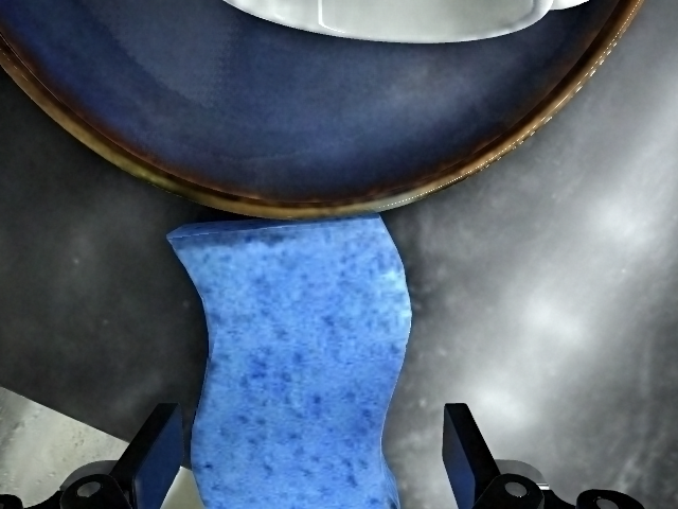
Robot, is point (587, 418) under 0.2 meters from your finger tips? yes
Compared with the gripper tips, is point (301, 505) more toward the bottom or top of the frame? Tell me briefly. Point (301, 505) is closer to the bottom edge than the gripper tips.
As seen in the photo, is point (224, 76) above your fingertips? Yes.
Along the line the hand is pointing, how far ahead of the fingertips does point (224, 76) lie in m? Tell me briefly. 0.012 meters along the approach axis.
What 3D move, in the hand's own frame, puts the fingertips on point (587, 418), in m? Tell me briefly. Move 0.112 meters right, 0.018 meters down and 0.023 meters forward.
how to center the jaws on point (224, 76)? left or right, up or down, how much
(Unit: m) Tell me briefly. Shift it 0.030 meters left and 0.115 meters up.
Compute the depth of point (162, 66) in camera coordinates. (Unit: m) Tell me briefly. The depth is 0.153 meters.
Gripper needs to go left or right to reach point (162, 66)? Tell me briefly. Easy: left.
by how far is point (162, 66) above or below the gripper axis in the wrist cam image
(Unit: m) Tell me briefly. Moving 0.118 meters up aligns it.
